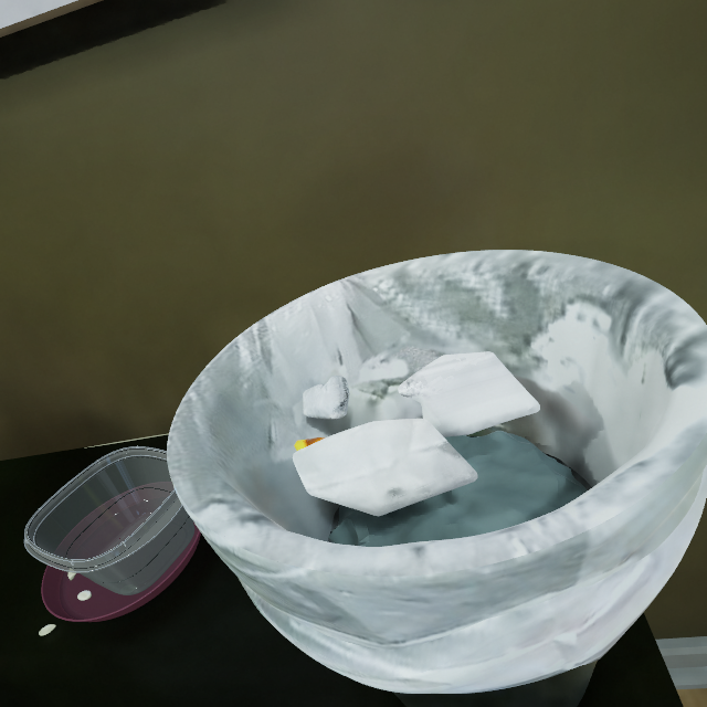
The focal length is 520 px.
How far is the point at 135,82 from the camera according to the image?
1.776 ft

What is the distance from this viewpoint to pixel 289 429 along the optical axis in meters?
0.377

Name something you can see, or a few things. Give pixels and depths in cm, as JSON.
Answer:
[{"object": "clear empty plastic container", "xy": [152, 545], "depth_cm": 53.1}]

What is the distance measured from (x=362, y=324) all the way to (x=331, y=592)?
0.241 metres

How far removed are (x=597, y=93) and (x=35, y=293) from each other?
0.699m

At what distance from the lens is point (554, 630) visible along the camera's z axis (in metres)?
0.199

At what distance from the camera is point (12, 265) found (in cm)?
66.7

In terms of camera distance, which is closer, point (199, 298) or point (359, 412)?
point (359, 412)

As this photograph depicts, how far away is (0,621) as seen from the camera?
0.574 m

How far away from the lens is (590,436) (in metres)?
0.358

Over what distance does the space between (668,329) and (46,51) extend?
2.021 feet

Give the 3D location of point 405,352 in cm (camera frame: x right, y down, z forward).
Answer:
(4.2, 0.0, 42.0)

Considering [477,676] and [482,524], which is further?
[482,524]

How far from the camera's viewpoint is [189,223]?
24.38 inches

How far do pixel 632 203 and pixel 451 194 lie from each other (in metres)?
0.195

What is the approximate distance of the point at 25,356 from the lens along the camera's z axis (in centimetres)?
74.3

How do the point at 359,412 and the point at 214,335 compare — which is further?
the point at 214,335

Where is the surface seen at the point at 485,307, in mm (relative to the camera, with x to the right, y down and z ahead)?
(98, -34, 389)
